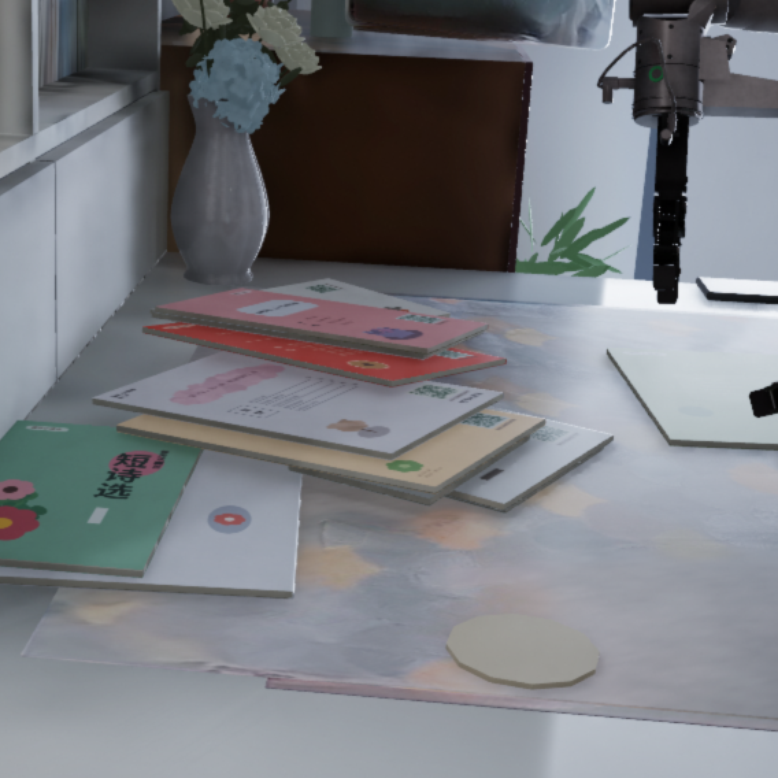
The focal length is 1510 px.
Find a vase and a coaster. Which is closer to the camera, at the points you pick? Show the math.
Vase: pixel (210, 218), depth: about 143.5 cm
Coaster: pixel (515, 663), depth: about 73.1 cm
Depths: 73.1 < 143.5
Closer to the camera: coaster
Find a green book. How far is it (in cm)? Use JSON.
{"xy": [74, 485], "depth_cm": 91.7}
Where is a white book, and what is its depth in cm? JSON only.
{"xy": [230, 554], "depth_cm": 83.9}
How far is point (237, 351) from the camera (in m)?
1.149
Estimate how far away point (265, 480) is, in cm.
95.2
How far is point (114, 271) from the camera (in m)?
1.341
